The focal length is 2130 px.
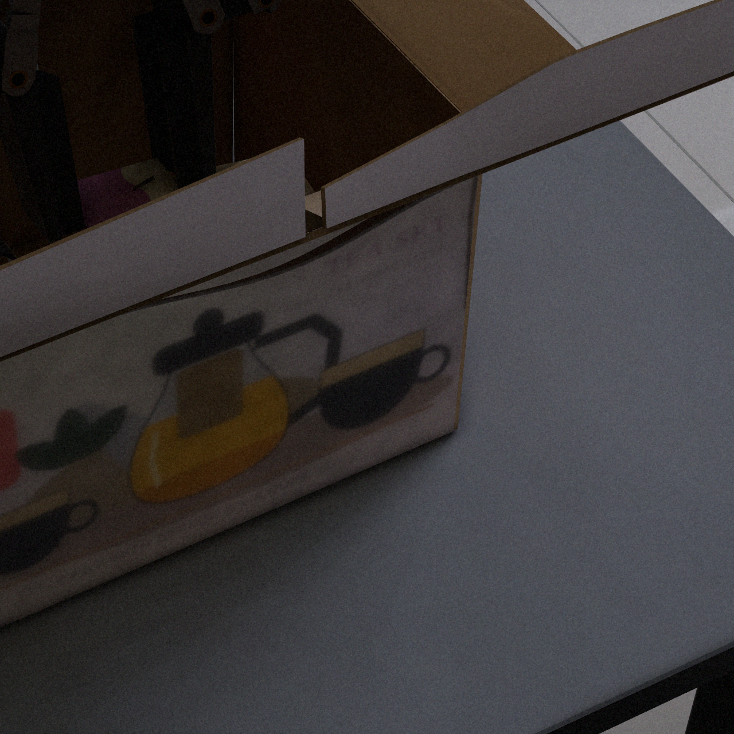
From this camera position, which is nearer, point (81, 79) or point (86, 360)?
point (86, 360)

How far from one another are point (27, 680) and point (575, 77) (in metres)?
0.278

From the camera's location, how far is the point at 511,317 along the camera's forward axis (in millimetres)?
752

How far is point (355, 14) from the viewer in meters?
0.665

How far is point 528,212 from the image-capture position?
0.792 metres

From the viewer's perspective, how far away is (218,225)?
0.423 metres

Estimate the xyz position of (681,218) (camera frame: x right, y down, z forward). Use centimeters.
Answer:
(11.7, -5.5, 79.4)

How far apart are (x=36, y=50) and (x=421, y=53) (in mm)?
117

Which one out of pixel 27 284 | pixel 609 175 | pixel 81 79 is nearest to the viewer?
pixel 27 284

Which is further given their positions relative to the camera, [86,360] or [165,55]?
[165,55]

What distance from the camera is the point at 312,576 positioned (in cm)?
66.7

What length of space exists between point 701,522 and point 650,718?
2.818 ft

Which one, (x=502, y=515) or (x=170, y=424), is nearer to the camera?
(x=170, y=424)

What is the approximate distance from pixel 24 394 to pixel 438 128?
18.7 cm

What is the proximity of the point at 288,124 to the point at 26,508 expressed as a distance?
19.1 centimetres

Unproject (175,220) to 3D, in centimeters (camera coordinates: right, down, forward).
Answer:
(-3.8, -2.9, 41.7)

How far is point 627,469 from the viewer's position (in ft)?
2.311

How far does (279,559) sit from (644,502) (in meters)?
0.122

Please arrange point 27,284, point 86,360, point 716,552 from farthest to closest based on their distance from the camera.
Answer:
point 716,552, point 86,360, point 27,284

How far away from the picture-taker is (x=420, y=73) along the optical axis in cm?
64.1

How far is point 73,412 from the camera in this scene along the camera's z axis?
1.973ft

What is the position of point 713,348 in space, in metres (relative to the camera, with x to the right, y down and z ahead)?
(0.121, -0.006, 0.746)

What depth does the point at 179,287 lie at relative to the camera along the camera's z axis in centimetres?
42.3
